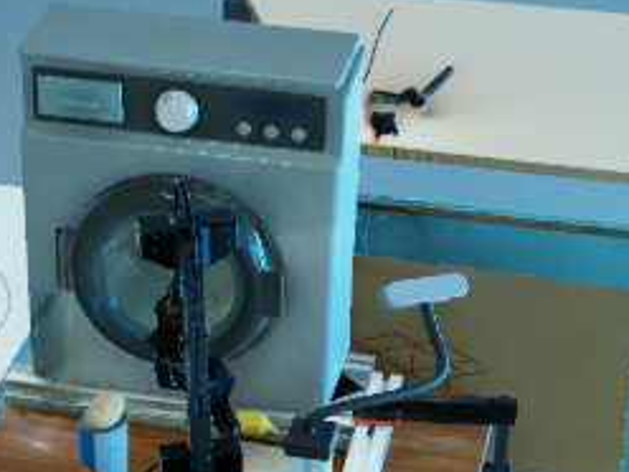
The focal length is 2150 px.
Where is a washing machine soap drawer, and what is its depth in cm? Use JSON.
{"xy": [51, 90], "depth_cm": 251.3}
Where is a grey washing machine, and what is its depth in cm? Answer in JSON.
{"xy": [308, 145], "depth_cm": 248.0}
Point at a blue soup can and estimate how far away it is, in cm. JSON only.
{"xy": [105, 458], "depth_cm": 256.7}
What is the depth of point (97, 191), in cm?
256.0
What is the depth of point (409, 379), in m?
2.830
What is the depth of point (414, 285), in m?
2.201
